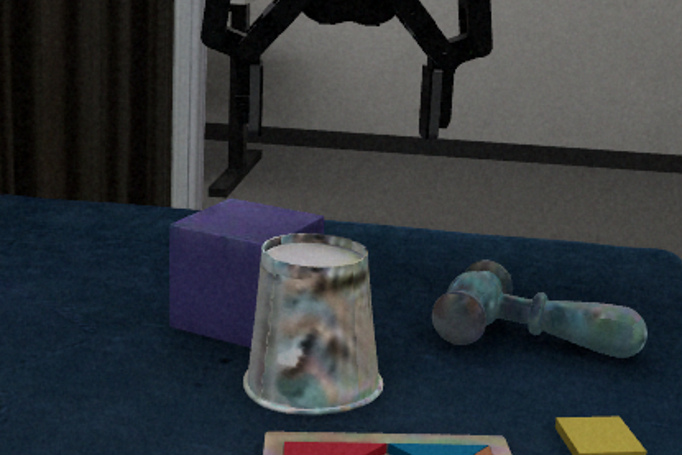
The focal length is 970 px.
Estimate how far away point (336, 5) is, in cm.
48.4
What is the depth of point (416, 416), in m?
0.516
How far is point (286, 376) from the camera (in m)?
0.511
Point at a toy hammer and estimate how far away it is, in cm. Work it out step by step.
Location: (490, 289)
Edge pixels: (437, 299), (640, 315)
Span in the image = √((640 - 437)² + (315 - 299)²) = 204 px
Real span ≈ 12.4 cm
Depth = focal length · real span / span in the image = 970 · 12.4 / 204 = 59.0 cm
